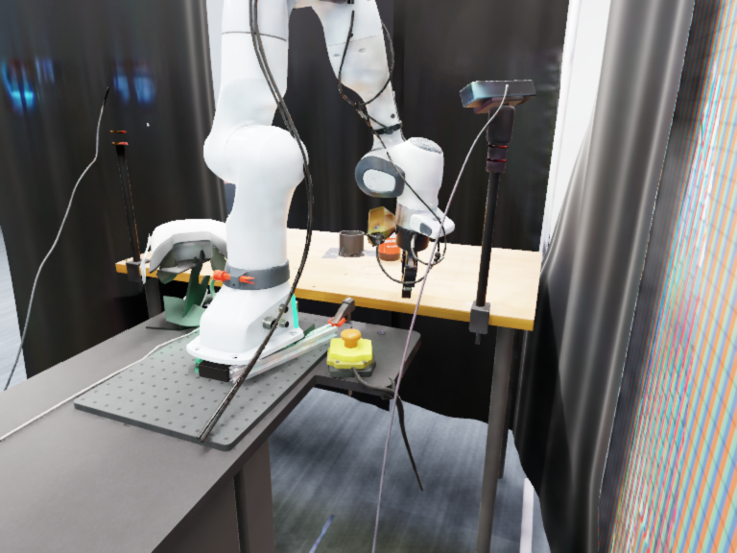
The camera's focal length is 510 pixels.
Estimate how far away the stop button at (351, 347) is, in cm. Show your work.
Physical span ~ 8.8 cm
Opposite edges: (351, 329), (351, 377)
Span in the image = 377 - 329 = 48 px
Depth = focal length * physical span / span in the image = 510 * 8.8 / 48 = 93.5 cm
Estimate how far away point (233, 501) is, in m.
0.741
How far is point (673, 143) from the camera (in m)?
1.055
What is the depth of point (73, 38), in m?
1.360
